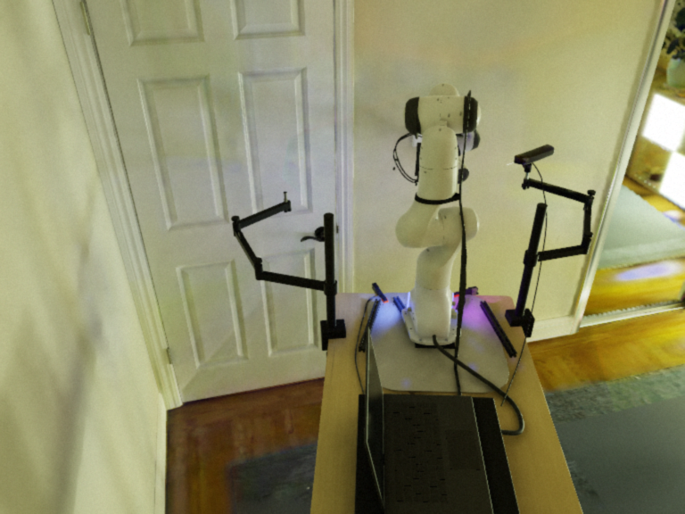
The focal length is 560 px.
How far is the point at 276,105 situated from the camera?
2.104 m

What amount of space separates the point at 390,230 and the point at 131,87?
1208 mm

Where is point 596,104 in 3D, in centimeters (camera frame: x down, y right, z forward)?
(-66.0, 110.1, 244.3)

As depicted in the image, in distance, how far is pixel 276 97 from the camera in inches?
82.17

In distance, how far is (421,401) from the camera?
1.453 metres

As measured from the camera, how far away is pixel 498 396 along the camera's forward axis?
1.597 m

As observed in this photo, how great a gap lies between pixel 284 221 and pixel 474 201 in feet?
2.846

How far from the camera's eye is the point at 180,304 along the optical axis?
247.9 cm

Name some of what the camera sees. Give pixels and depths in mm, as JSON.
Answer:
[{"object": "laptop", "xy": [446, 428], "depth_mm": 1378}]

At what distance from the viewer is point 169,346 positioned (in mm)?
2590

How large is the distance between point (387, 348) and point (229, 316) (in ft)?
3.444

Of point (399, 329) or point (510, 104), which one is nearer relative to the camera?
point (399, 329)

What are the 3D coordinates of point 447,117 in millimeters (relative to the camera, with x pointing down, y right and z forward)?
(-390, 293, 1572)

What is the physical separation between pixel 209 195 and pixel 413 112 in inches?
38.84

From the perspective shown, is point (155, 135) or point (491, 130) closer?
point (155, 135)

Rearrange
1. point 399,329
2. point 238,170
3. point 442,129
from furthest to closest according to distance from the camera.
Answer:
point 238,170 > point 399,329 > point 442,129

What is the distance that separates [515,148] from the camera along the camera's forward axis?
96.99 inches

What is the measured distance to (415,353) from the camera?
1739 mm
